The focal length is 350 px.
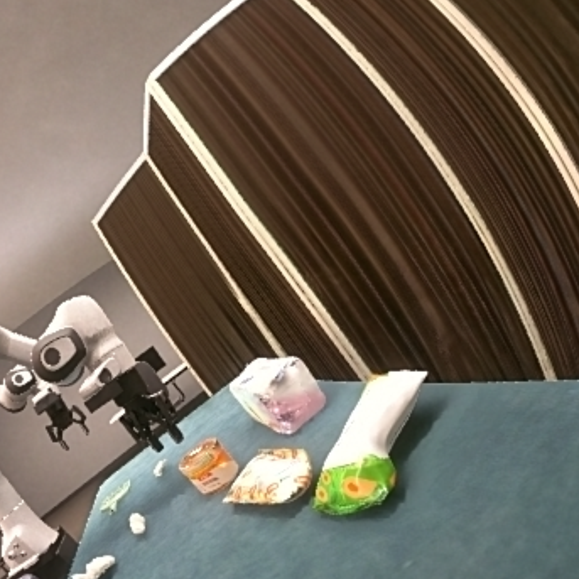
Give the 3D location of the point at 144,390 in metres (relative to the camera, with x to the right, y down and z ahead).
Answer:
(-0.272, 0.185, 0.602)

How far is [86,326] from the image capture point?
1.864ft

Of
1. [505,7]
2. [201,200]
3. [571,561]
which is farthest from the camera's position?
[201,200]

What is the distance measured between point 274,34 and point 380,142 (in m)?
0.448

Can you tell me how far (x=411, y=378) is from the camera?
36.4 centimetres

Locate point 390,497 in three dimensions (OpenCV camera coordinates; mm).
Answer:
(97, 194, 283)

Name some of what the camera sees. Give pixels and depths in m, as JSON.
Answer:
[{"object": "packet", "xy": [277, 485], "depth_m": 0.363}, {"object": "bag", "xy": [363, 478], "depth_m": 0.285}, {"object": "round container", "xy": [211, 480], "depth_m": 0.499}]

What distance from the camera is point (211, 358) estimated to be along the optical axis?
1.571 metres

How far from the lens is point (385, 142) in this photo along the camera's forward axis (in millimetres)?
843

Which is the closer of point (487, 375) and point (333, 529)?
point (333, 529)

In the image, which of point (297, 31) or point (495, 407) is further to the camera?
point (297, 31)

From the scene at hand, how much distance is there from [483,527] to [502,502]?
2.5cm

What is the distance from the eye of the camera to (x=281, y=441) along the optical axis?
0.557 m

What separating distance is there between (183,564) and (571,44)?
2.415ft

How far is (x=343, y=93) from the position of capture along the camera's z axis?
838 millimetres

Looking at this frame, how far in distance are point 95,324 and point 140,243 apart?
103.3 cm

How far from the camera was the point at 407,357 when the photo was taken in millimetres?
979

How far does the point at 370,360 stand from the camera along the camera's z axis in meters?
1.013
